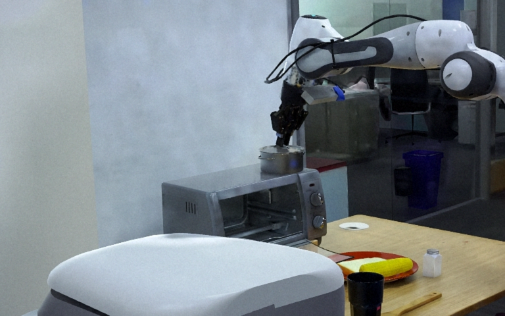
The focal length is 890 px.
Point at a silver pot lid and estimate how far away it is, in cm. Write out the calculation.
Location: (275, 149)
Opposite edges: (258, 148), (304, 148)
Span in pixels = 304 - 258 = 46 px
Real span ≈ 12.3 cm
Depth = focal length * real span / span in pixels = 890 * 12.3 / 46 = 238.0 cm
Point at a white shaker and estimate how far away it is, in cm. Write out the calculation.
Location: (431, 264)
Opposite edges: (432, 254), (432, 277)
Span in pixels = 277 - 254 = 23 px
Real span ≈ 5.8 cm
Depth = focal length * real span / span in pixels = 890 * 5.8 / 23 = 224.4 cm
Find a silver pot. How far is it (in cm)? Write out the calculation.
Location: (287, 166)
Opposite edges: (260, 162), (303, 162)
Span in pixels = 303 - 260 = 43 px
Real span ≈ 11.3 cm
Depth = focal length * real span / span in pixels = 890 * 11.3 / 43 = 233.9 cm
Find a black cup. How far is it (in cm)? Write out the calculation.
Location: (361, 296)
Opposite edges: (348, 293), (383, 293)
Span in pixels = 383 - 348 = 35 px
Real span ≈ 7.2 cm
Depth = focal length * real span / span in pixels = 890 * 7.2 / 35 = 183.1 cm
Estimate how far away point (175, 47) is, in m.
2.411
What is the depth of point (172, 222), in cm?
226.5
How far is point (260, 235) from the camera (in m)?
2.414
